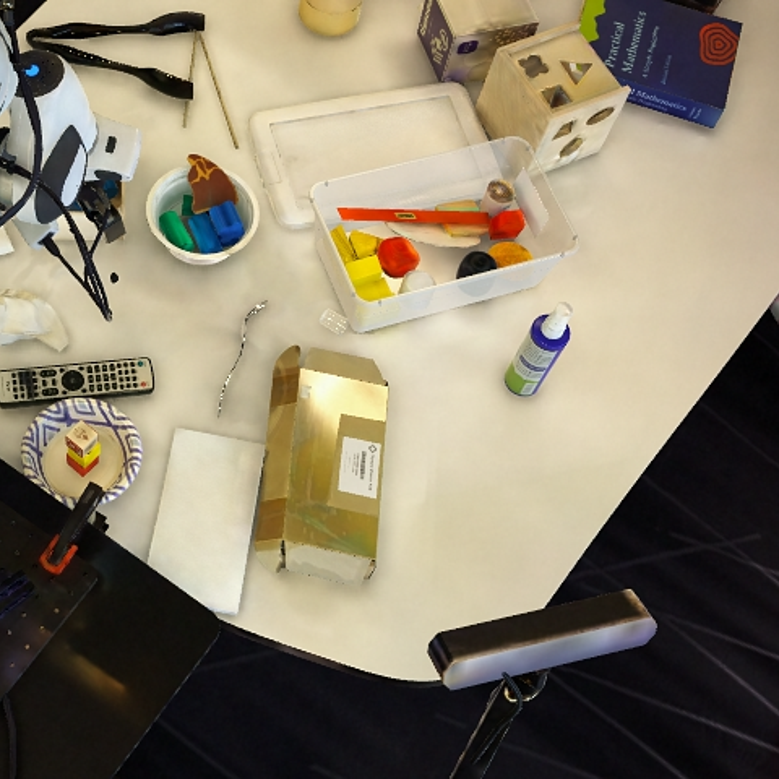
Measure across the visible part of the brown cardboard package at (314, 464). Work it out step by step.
True size ~ 14.9 cm
Edges: (264, 459), (382, 472)
Apparent size = sqrt((382 - 264)**2 + (472 - 459)**2) = 119 px
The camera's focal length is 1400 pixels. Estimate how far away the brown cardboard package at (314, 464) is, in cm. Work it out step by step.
Depth = focal length * true size / apparent size = 1400 * 14.9 / 119 = 175.3 cm
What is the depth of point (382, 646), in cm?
170.8
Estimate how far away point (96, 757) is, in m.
1.477
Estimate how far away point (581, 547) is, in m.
1.791
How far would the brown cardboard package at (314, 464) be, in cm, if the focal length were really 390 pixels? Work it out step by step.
Depth = focal length * true size / apparent size = 390 * 14.9 / 119 = 48.8 cm
